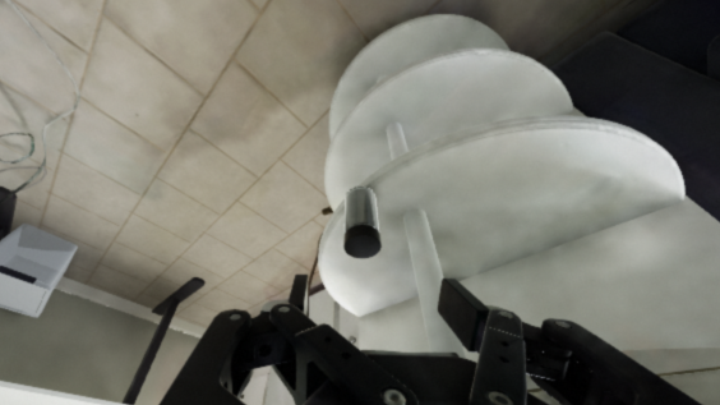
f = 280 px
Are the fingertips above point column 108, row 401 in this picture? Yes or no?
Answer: Yes
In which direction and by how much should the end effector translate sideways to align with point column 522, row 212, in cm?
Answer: 25.3 cm right
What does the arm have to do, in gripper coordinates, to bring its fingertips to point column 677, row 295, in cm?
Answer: 38.7 cm right / 7.8 cm down / 14.4 cm forward
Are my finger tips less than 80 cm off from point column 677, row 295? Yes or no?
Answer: Yes
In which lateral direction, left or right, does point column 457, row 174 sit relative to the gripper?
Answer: Right
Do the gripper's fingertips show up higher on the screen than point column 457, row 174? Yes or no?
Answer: No
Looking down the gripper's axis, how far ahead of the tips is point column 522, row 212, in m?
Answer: 0.234 m
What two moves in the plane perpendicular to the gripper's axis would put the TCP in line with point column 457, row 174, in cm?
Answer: 14.1 cm right / 5.9 cm up
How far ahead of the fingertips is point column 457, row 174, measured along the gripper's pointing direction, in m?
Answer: 0.205 m
